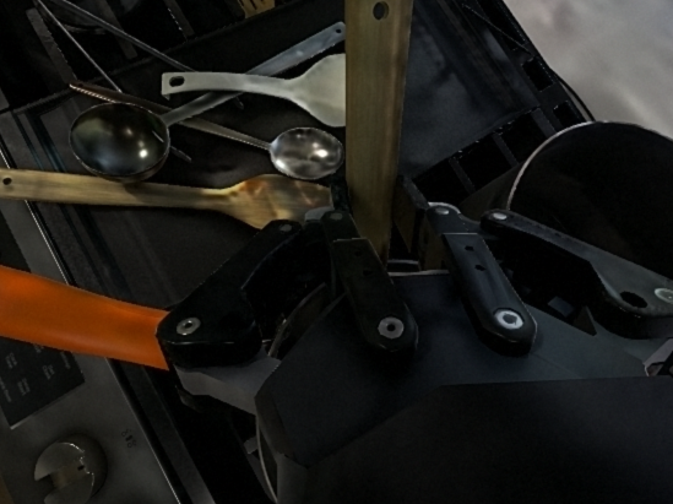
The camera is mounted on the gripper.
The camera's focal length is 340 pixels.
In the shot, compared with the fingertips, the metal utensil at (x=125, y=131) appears higher.
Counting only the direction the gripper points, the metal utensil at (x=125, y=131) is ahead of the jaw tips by 17cm.
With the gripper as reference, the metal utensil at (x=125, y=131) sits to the left.
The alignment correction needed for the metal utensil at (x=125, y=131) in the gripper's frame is 19cm to the left and 1cm down.
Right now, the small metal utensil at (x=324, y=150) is 18cm from the gripper tips.
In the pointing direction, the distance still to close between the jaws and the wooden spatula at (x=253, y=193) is 14cm.
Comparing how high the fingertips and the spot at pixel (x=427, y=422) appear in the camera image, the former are higher.
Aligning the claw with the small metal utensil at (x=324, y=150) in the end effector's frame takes 1cm to the left and 3cm down.
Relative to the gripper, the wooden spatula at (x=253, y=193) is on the left.
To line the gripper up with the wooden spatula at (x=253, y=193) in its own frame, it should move 8cm to the left and 6cm down.
